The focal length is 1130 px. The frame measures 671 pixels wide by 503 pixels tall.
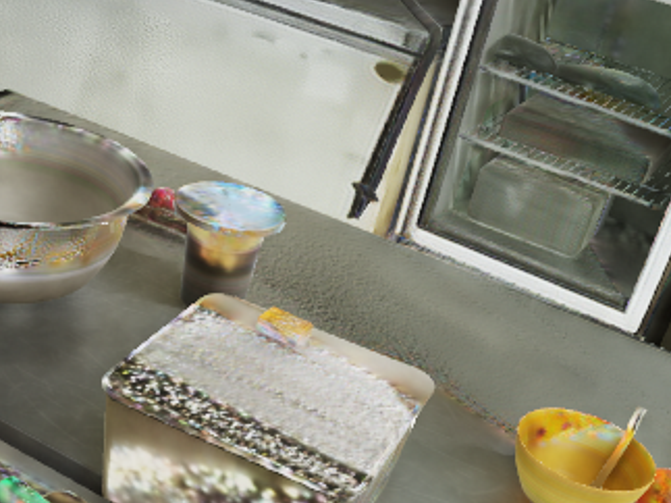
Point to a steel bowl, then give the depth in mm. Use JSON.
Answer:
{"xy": [5, 210], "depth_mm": 1203}

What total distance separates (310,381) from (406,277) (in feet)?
1.531

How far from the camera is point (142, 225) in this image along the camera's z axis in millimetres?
1275

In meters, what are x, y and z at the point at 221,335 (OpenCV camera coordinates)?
(-0.090, 0.066, 0.885)

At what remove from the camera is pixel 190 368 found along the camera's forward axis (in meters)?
0.831

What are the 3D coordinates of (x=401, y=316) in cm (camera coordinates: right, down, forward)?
(6.9, 7.0, 121.6)

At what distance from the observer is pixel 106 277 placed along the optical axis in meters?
1.147

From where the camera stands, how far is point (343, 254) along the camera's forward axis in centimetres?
132.4

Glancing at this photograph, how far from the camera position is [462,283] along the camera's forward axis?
132.4cm

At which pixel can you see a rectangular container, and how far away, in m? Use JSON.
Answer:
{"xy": [244, 379], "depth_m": 0.835}

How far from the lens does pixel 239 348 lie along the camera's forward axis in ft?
2.870

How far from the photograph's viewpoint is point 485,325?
1.242 m

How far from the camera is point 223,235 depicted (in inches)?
42.56

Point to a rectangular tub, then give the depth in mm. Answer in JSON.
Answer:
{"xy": [219, 499], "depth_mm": 785}
